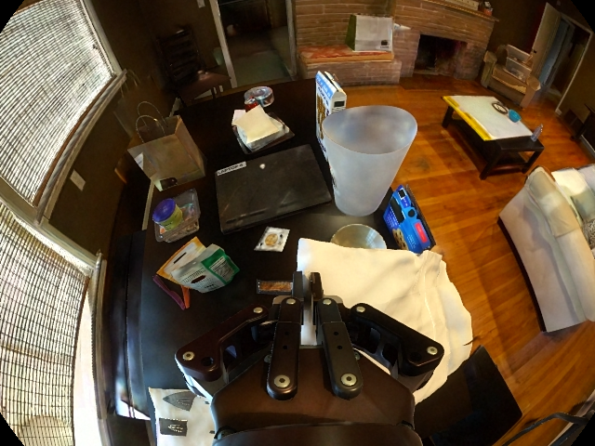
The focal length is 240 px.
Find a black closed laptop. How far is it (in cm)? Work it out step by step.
Pixel: (265, 198)
Opposite edges: (217, 203), (321, 173)
Apparent span = sqrt((321 - 217)^2 + (203 - 173)^2) = 108 px
True span ≈ 38.9 cm
Distance from the camera = focal length * true span / apparent span = 240 * 38.9 / 108 = 86.4 cm
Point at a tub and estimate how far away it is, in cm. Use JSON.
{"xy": [169, 207], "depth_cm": 71.3}
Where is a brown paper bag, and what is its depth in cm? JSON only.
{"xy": [174, 163], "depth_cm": 81.4}
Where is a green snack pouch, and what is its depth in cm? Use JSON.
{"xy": [192, 273], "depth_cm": 54.9}
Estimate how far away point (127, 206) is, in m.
1.46
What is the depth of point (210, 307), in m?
0.67
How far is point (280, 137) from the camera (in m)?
1.02
